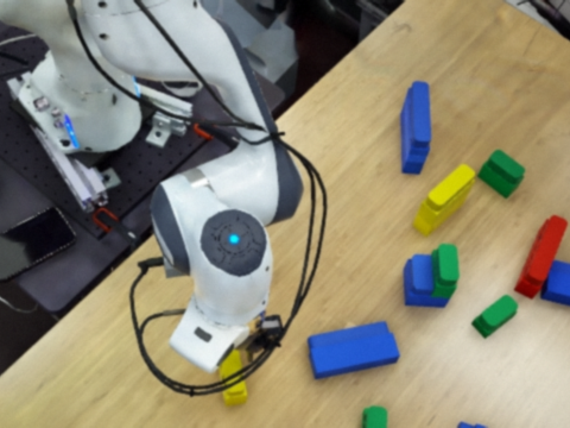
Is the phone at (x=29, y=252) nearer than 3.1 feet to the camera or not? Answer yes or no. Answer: No.
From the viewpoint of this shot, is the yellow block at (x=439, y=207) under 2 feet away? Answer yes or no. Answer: No.
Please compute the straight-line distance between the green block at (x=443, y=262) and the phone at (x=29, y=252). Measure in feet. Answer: 2.2 feet.
